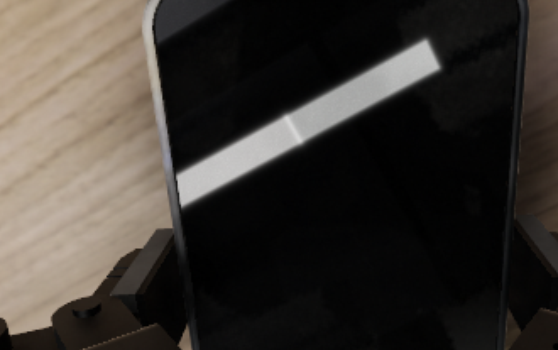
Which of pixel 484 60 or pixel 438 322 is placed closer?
pixel 484 60

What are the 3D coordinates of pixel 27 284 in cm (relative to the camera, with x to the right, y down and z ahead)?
(-7.5, 3.3, 18.7)

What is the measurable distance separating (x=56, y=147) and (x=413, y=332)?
109 millimetres

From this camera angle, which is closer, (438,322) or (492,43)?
(492,43)

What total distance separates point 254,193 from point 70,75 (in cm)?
6.6

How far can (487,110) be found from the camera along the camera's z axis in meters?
0.124

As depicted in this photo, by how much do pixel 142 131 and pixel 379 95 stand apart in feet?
0.240

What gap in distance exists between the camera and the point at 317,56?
123mm

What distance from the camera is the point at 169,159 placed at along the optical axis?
0.132 meters

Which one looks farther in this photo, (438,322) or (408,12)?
(438,322)

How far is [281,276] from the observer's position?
0.140 m

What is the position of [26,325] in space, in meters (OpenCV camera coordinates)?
(-0.078, 0.047, 0.192)

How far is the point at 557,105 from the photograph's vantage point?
158 mm

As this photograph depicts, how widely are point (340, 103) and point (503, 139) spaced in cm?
3.6

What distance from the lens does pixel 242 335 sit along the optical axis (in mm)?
146

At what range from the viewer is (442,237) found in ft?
0.440

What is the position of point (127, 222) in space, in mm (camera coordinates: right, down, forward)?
(-43, 14, 178)

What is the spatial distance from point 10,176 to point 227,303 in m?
0.077

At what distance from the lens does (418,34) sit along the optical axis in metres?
0.120

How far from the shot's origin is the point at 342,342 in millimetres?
145
